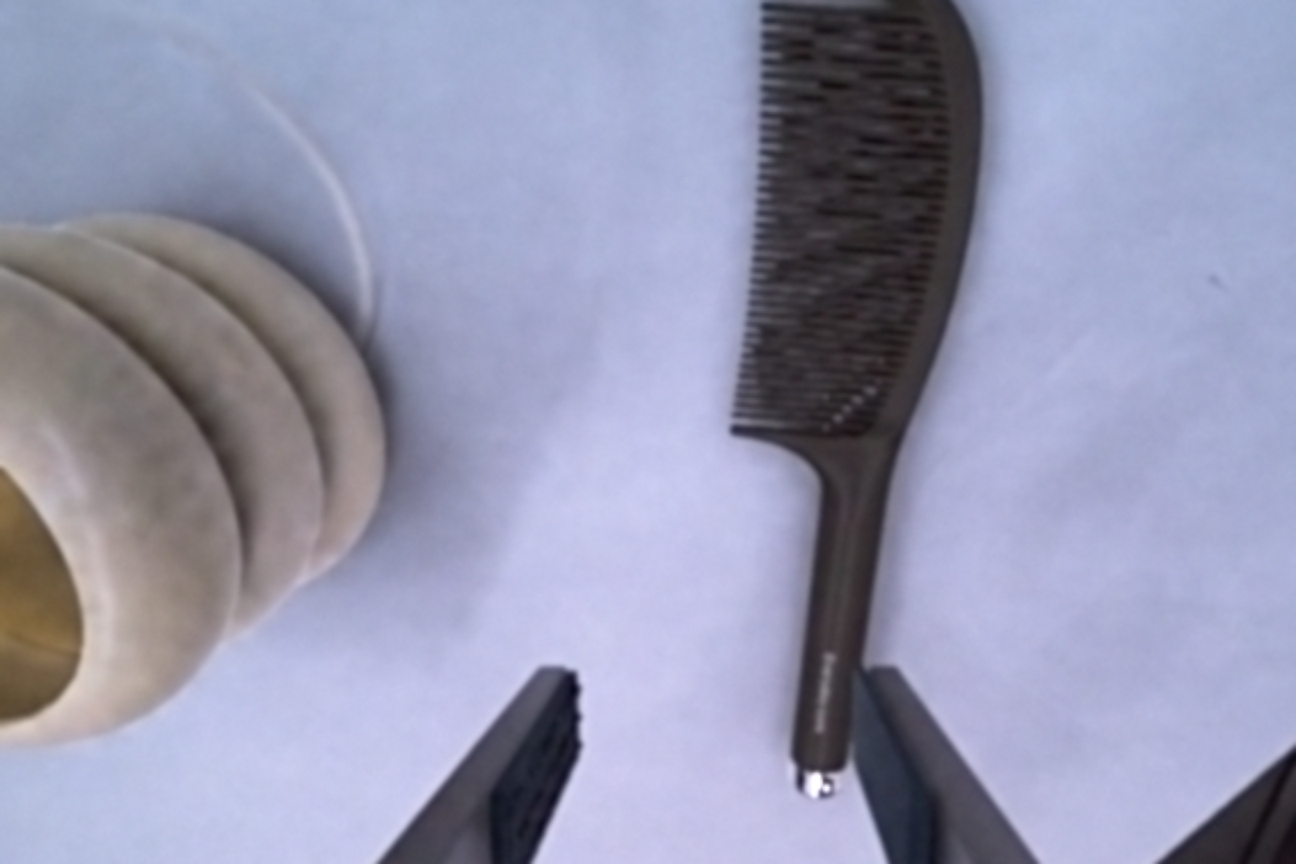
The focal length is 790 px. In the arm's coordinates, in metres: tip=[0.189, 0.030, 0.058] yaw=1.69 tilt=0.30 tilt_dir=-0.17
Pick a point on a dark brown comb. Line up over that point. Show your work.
Dark brown comb: pixel (853, 538)
Going straight down, the gripper lands at: (746, 537)
Offset right in the picture ~ 0.029 m
Offset up in the picture ~ 0.011 m
Picture right, in the arm's axes = (cos(yaw), sin(yaw)) = (cos(1.69), sin(1.69)) = (-0.119, 0.993)
Picture up, in the arm's axes = (-sin(yaw), cos(yaw)) = (-0.993, -0.119)
Move = offset right * picture right + offset up * picture up = 0.029 * (-0.119, 0.993) + 0.011 * (-0.993, -0.119) = (-0.014, 0.027) m
New position = tip + move = (0.189, 0.030) + (-0.014, 0.027) = (0.175, 0.057) m
Distance to move = sqrt((-0.014)**2 + 0.027**2) = 0.030 m
Lined up already (within 0.02 m)? 0.030 >= 0.02, so no
